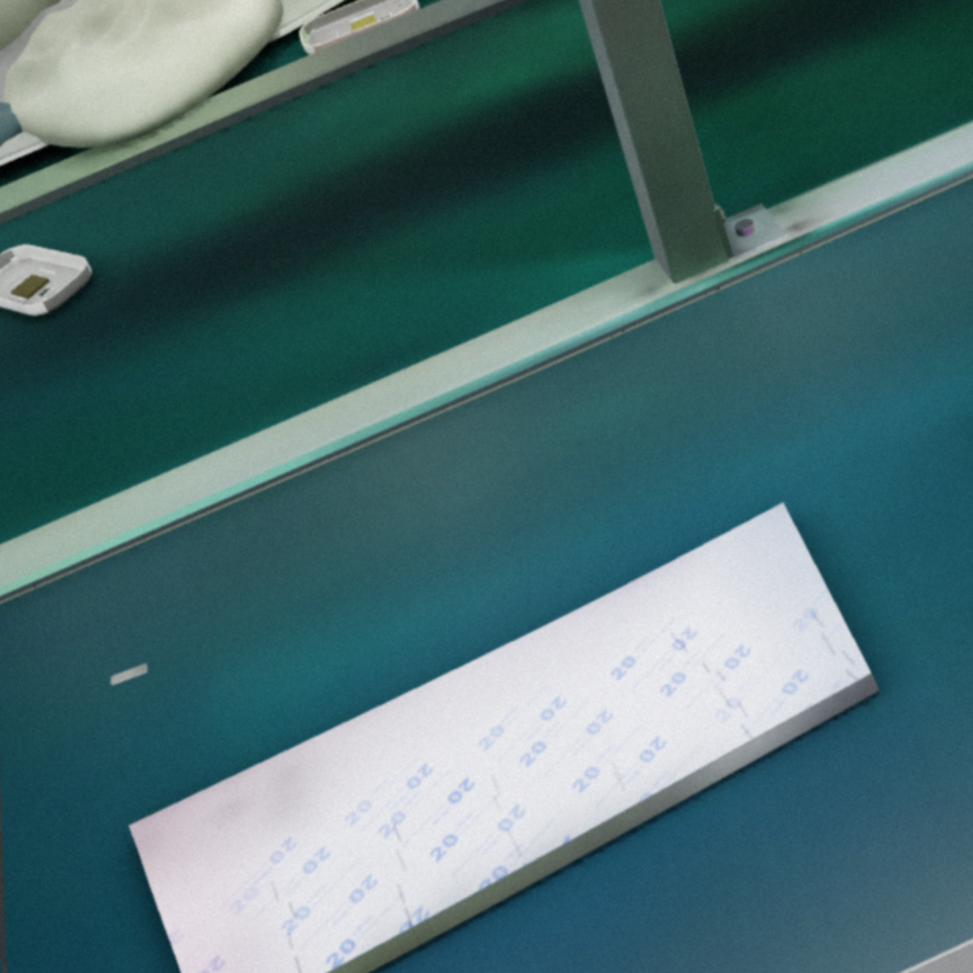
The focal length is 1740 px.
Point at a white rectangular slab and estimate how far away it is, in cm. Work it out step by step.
Pixel: (363, 867)
Opposite edges: (169, 938), (837, 609)
Size in the image = √((837 - 169)² + (938 - 609)²) = 745 px
True size ≈ 31.1 cm
Depth = focal length × true size / size in the image = 1740 × 31.1 / 745 = 72.6 cm
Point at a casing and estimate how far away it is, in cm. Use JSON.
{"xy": [63, 273], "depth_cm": 122.4}
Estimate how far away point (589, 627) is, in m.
0.785
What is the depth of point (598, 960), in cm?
66.4
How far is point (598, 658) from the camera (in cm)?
76.8
